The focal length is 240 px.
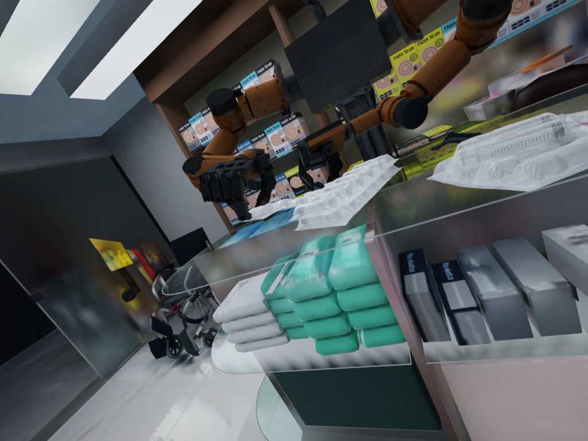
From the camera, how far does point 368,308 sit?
43.8 cm

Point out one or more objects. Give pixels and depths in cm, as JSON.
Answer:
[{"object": "pale wrapped packs", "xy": [256, 316], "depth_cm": 56.8}]

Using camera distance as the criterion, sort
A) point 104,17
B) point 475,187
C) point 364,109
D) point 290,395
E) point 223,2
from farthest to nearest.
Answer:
point 223,2 → point 104,17 → point 364,109 → point 290,395 → point 475,187

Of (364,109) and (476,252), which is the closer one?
(476,252)

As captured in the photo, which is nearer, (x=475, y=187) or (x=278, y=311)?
(x=475, y=187)

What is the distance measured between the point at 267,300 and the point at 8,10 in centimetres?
180.5

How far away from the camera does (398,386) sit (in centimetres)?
51.4

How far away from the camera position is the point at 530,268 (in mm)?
367

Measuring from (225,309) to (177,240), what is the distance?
195.4cm

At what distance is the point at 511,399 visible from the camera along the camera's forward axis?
1.344 ft

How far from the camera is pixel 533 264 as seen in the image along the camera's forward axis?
37.1cm

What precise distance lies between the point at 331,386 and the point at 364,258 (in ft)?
1.22

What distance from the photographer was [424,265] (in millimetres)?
447

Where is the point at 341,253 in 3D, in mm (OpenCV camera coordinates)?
(88, 61, 446)

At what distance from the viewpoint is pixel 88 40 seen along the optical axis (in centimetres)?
163.0

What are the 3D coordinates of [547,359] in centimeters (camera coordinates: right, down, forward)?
(38.5, 21.1, 36.8)

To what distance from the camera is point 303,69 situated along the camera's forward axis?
38.01 inches

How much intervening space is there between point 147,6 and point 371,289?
1.99 meters
